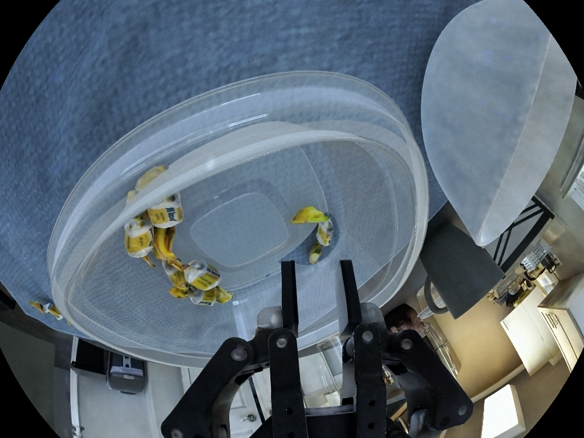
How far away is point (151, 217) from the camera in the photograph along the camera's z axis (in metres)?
0.089

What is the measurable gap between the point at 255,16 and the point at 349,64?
0.049 meters

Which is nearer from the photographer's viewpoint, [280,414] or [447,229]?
[280,414]

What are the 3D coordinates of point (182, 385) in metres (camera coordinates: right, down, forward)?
(-0.741, 1.122, 1.053)

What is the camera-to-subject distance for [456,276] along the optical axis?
19.9 centimetres

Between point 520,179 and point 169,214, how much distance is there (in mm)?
250

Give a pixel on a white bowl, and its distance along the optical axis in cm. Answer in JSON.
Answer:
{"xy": [477, 141], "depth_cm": 5.5}

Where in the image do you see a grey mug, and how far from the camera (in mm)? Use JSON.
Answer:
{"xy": [463, 260], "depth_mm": 199}

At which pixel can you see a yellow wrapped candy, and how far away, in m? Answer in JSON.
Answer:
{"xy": [299, 217], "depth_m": 0.136}

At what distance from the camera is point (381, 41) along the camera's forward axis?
0.078 metres

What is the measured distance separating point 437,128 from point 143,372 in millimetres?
1824

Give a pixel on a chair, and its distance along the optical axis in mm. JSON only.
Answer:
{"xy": [526, 243], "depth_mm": 660}

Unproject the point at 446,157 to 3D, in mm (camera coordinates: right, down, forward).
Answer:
(69, -27, 78)

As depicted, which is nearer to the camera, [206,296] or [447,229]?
[206,296]

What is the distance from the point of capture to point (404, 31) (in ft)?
0.244

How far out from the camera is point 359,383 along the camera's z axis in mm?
64

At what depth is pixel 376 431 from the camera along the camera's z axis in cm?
4.8

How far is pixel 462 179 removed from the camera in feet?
0.234

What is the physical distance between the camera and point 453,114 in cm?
6.3

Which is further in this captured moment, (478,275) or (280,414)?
(478,275)

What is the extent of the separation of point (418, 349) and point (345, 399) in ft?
0.137
